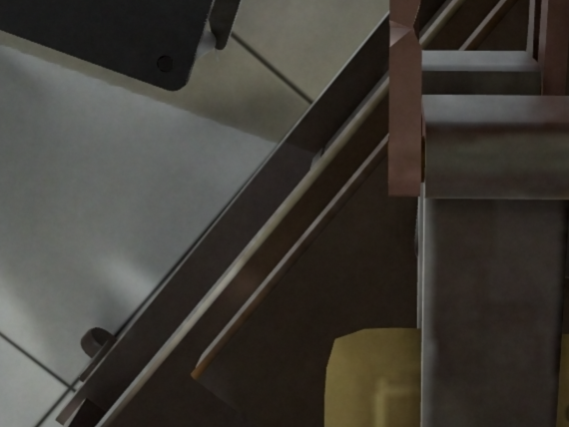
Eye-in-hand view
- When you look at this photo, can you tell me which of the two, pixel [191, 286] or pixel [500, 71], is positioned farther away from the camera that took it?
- Pixel [191, 286].
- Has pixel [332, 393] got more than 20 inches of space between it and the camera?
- No.
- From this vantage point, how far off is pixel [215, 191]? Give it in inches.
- Roughly 46.1 inches.
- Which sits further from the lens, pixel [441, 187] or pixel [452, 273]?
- Pixel [452, 273].
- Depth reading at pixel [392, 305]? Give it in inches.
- Roughly 17.8 inches.
